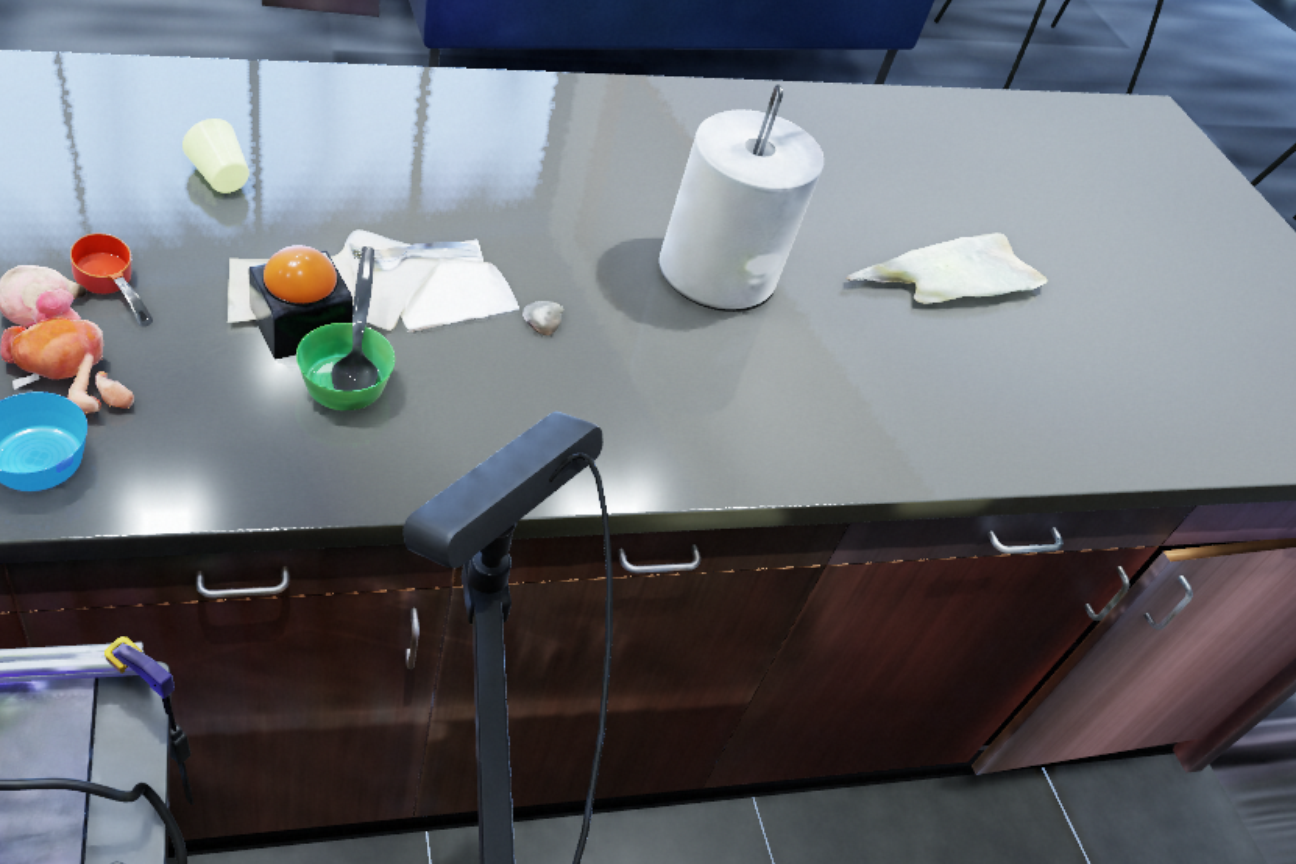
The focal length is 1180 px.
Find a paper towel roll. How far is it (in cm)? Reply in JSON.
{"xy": [715, 265], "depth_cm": 161.0}
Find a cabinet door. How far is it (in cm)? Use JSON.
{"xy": [972, 640], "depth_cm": 182.6}
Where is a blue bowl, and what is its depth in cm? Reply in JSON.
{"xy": [28, 426], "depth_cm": 134.3}
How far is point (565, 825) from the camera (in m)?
2.088
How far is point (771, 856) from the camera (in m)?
2.106
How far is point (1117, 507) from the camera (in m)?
1.562
